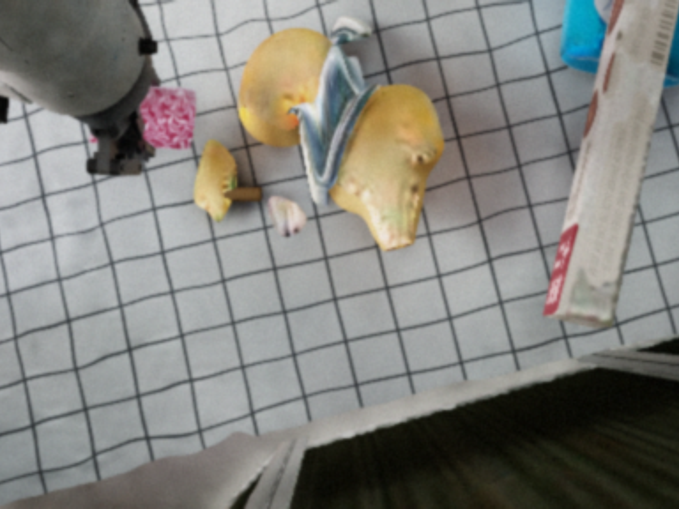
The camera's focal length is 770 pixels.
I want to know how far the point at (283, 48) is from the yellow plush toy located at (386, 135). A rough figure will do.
4 in
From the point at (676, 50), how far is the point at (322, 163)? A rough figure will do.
12 in
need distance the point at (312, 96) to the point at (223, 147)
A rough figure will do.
4 in
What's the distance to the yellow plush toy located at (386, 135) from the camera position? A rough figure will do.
24 in
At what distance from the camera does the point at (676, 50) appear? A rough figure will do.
25 in
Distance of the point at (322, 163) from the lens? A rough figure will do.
25 in
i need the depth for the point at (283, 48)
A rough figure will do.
25 in
